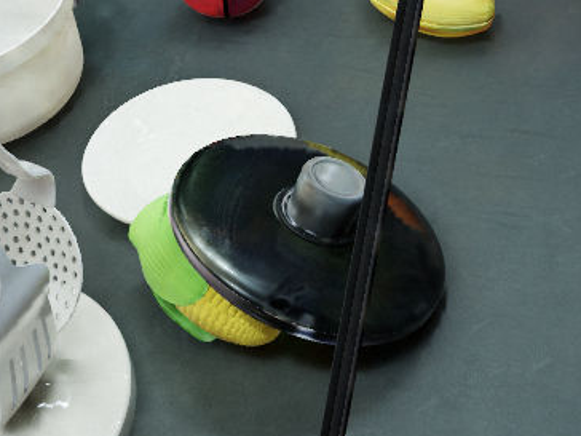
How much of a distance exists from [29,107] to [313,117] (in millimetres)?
137

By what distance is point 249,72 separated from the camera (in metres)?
0.593

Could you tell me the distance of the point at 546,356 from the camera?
1.457 feet

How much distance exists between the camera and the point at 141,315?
48.8 cm

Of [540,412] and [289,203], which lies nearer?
[540,412]

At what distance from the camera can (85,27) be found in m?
0.644

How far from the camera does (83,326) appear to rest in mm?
474

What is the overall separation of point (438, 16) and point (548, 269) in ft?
0.503

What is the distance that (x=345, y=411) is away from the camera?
0.252 ft

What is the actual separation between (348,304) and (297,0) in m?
0.568

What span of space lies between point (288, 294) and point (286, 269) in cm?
1.2

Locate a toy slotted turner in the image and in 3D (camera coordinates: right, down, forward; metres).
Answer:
(15, 334), at (-0.093, 0.039, 0.398)

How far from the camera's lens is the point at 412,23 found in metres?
0.075

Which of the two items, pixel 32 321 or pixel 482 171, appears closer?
pixel 32 321

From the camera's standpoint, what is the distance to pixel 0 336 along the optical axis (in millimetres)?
386

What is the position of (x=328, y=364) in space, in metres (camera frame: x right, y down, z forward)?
(0.014, 0.056, 0.456)

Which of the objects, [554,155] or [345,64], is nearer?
[554,155]

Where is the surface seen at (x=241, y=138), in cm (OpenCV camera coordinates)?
(-2.0, -3.3, 49.0)
